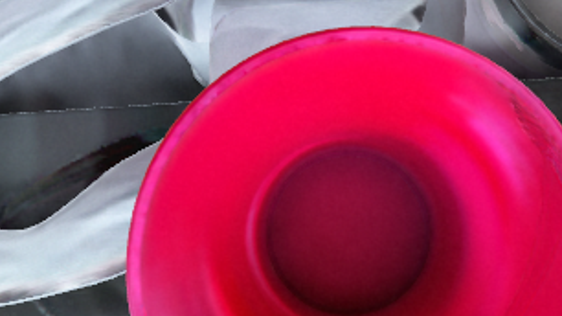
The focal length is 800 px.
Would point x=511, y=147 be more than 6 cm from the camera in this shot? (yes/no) Yes.
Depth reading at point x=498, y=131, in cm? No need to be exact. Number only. 13
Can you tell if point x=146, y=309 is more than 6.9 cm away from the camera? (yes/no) Yes.
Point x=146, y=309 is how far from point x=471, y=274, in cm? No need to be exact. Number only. 8
